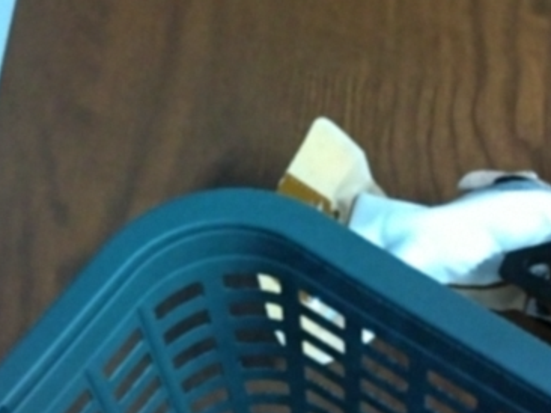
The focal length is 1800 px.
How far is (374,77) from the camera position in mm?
1156

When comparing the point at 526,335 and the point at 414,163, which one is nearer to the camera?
the point at 526,335

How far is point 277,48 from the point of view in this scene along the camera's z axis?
1.173m

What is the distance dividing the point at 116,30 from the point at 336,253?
0.458 meters

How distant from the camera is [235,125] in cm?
114.6

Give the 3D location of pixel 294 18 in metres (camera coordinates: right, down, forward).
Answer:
(0.012, -0.123, 1.184)

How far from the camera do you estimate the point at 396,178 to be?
111.7 cm

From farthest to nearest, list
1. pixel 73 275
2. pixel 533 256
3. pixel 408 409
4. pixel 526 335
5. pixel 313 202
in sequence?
pixel 73 275
pixel 313 202
pixel 533 256
pixel 408 409
pixel 526 335

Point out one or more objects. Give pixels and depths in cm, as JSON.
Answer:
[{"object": "dark grey plastic basket", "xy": [297, 241], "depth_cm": 78.1}]

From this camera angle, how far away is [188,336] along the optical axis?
2.768 feet

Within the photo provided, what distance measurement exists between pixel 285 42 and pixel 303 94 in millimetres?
42

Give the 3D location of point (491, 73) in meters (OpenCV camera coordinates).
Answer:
(0.137, -0.084, 1.149)

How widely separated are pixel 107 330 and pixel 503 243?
27.9 cm

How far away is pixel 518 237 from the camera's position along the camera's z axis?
98.0 centimetres

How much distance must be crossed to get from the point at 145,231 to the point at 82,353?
0.060 metres

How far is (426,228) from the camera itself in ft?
3.234

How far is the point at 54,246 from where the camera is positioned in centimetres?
111.4

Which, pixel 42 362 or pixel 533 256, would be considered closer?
pixel 42 362
